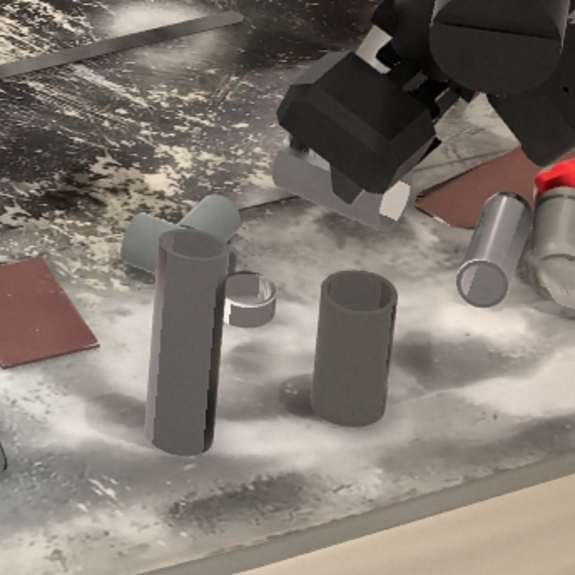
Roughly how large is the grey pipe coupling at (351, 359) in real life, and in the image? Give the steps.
True span ≈ 7.0 cm
Endpoints: (345, 426), (361, 271)
Span in the image = sqrt((361 - 345)^2 + (426 - 271)^2) = 156 px
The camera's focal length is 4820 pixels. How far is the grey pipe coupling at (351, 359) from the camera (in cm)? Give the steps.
Distance = focal length * true span / span in the image = 4820 * 7.0 / 156 = 216.3 cm
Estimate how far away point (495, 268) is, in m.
2.21
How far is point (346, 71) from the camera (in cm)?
215.6
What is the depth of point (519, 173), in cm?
231.3
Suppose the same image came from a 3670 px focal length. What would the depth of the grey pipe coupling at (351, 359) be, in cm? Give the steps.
Distance = focal length * true span / span in the image = 3670 * 7.0 / 156 = 164.7 cm
